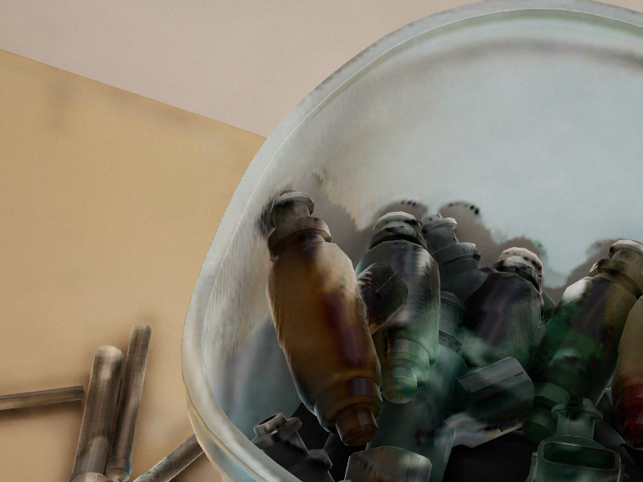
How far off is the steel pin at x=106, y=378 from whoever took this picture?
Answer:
around 72.3cm
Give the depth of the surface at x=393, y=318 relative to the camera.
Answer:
around 64.4cm
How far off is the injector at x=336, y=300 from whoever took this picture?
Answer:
around 62.2cm
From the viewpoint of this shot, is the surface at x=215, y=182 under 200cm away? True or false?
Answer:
true
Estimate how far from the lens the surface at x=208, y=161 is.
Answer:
around 78.9cm
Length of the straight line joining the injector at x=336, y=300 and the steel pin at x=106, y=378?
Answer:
around 11.7cm
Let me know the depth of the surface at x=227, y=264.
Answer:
around 61.9cm
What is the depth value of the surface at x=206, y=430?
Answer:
around 58.5cm
